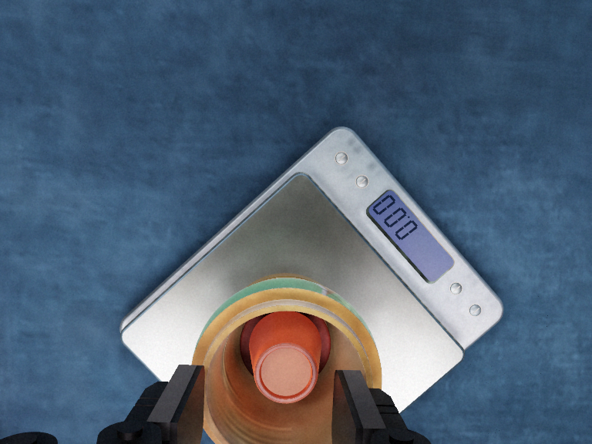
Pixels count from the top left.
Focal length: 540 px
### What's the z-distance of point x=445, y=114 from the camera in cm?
21.9 cm

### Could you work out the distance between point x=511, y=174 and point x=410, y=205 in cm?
4.7 cm

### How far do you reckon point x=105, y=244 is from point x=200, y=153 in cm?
5.4 cm

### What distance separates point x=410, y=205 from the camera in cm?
21.3 cm

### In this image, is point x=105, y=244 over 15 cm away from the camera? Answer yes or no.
Yes

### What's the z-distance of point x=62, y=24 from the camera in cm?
21.1 cm

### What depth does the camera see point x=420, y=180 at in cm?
22.2 cm

